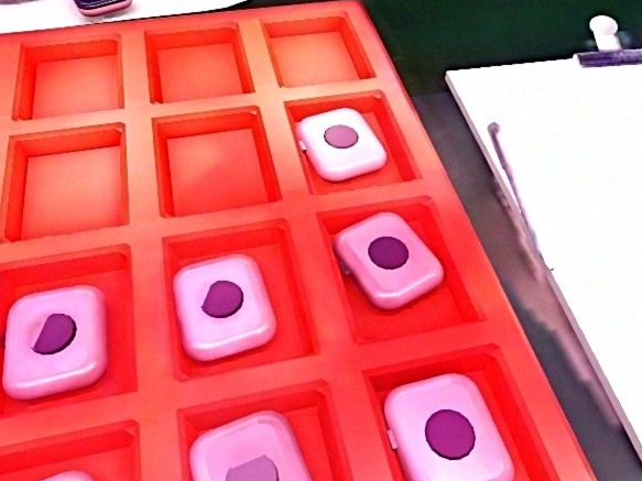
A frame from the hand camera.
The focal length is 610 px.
Is the rounded square block at (63, 358) more than 3 centimeters wide, edge to edge? -> yes
how far away is the rounded square block at (63, 358) from the camera in this shot -> 23.1 centimeters
